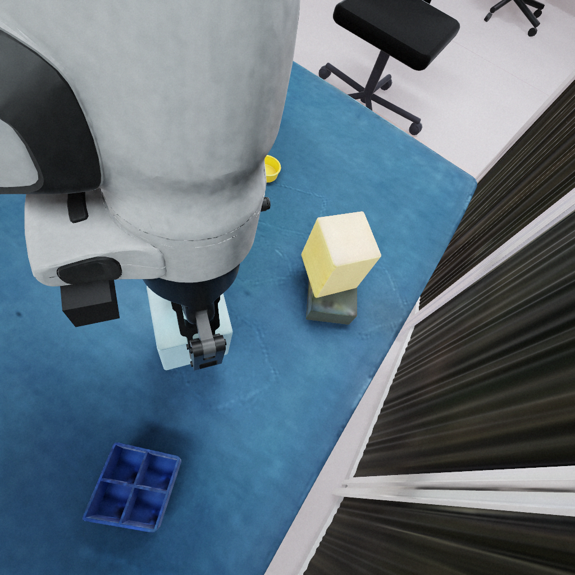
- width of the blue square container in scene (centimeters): 6.5
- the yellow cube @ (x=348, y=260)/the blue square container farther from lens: yellow cube
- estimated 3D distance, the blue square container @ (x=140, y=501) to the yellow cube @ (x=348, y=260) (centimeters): 32.9
